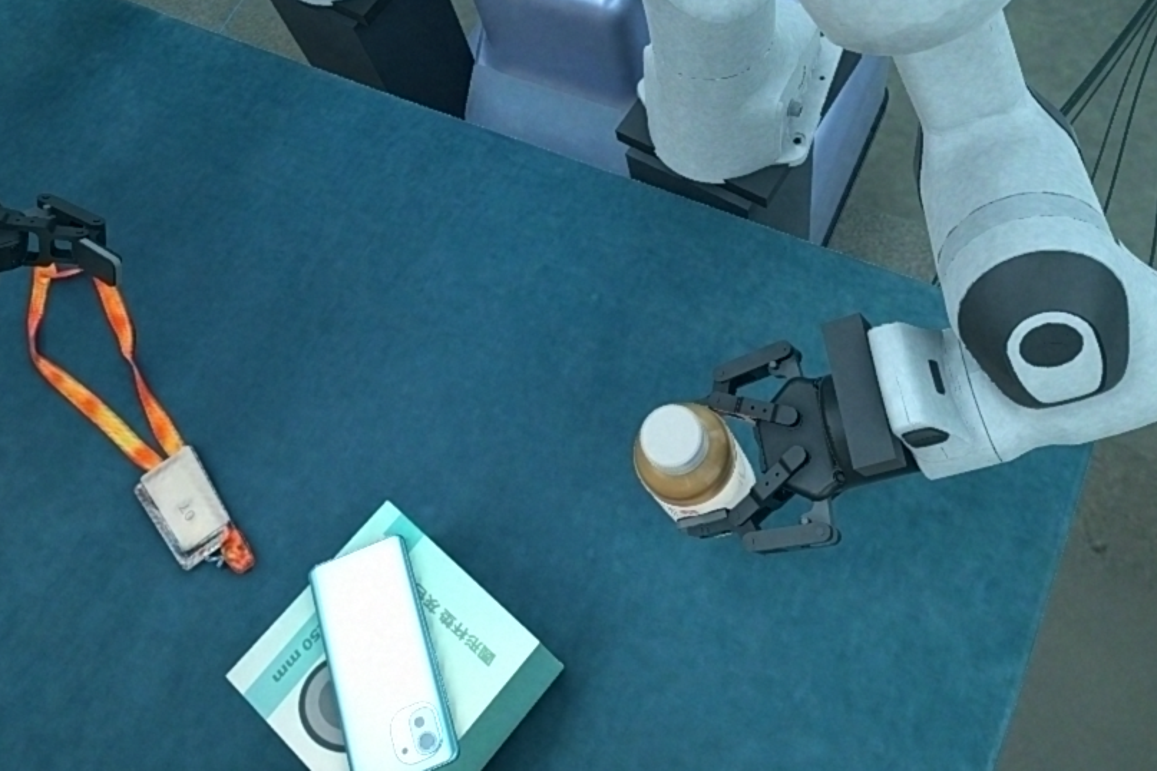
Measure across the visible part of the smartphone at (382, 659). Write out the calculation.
True size ≈ 7.5 cm
Edges: (328, 673), (432, 647)
Size in the image = sqrt((432 - 328)^2 + (673 - 647)^2) = 107 px
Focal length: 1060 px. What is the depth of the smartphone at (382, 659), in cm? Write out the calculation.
Distance from the camera = focal length * true size / size in the image = 1060 * 7.5 / 107 = 74.3 cm
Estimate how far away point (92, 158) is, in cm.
112.4
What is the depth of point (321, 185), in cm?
107.6
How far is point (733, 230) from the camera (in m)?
1.002
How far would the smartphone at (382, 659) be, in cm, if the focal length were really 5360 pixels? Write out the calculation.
Distance from the camera = focal length * true size / size in the image = 5360 * 7.5 / 107 = 375.7 cm
